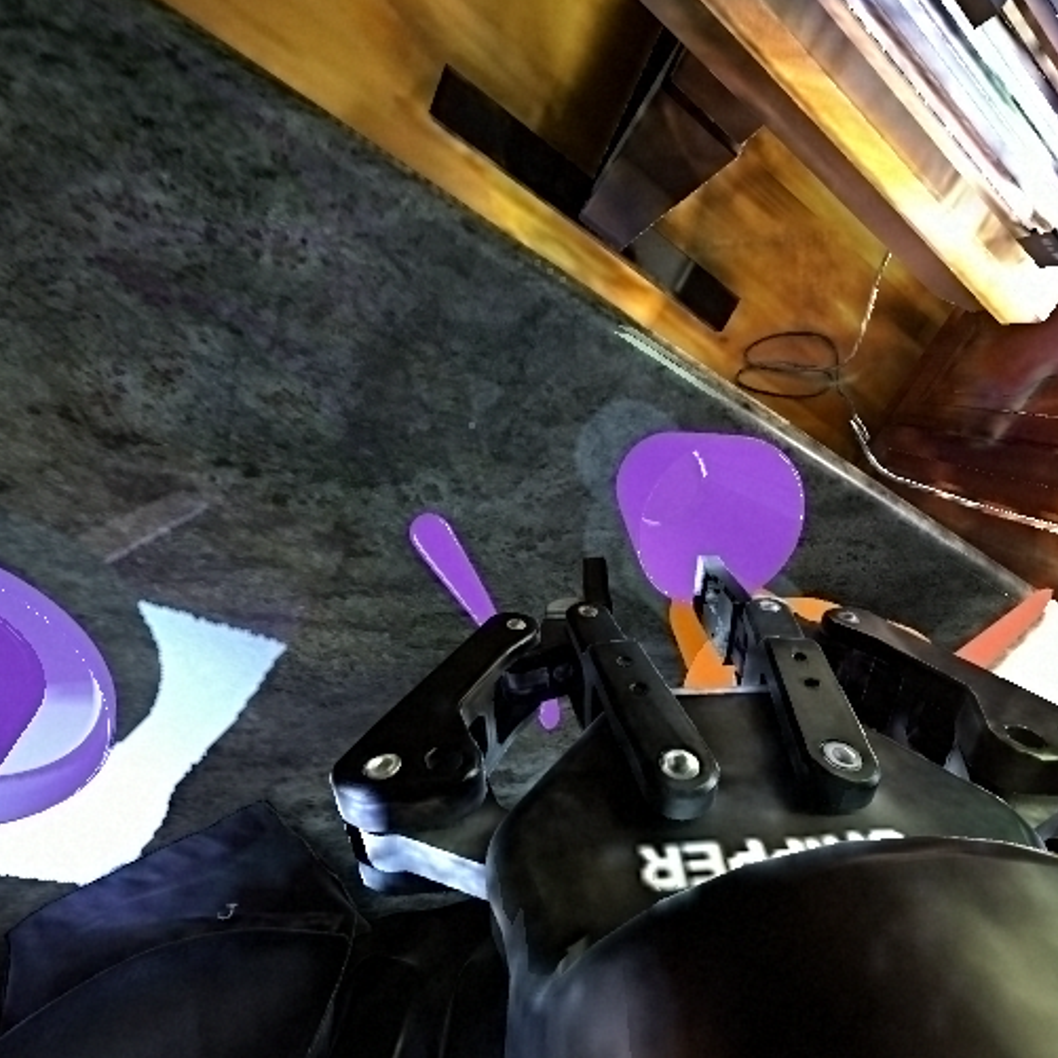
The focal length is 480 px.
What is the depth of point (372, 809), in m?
0.074
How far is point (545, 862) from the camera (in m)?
0.066
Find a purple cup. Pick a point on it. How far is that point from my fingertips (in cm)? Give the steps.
Where the fingertips would meet: pixel (648, 581), depth ≈ 17.2 cm
Purple cup: pixel (752, 480), depth ≈ 24.0 cm
Ahead = object depth - fingertip depth = 24.0 - 17.2 = 6.8 cm
Right of the fingertips ≈ 6.0 cm
Down from the fingertips ≈ -5.1 cm
Total distance = sqrt(ahead^2 + right^2 + down^2) = sqrt(6.8^2 + 6.0^2 + (-5.1)^2) = 10.4 cm
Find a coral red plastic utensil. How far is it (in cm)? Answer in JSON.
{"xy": [1004, 634], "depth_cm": 19.5}
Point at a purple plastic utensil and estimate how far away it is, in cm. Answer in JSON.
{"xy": [465, 579], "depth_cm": 28.1}
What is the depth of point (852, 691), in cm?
13.2
